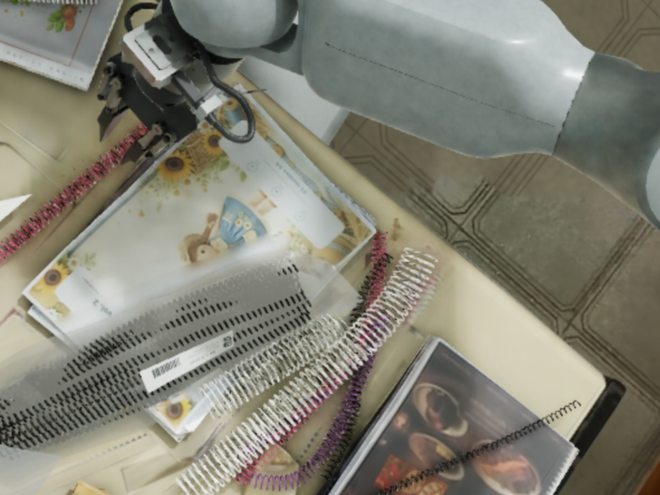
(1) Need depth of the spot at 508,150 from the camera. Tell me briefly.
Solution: 0.6 m or so.
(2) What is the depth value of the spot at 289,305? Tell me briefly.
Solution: 0.9 m.
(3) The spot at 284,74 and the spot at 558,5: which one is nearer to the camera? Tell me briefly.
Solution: Should be the spot at 284,74.
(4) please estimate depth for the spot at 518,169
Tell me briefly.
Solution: Roughly 1.8 m from the viewpoint.
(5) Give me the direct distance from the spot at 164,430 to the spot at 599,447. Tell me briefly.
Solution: Looks like 1.2 m.
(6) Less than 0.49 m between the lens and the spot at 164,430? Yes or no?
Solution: No
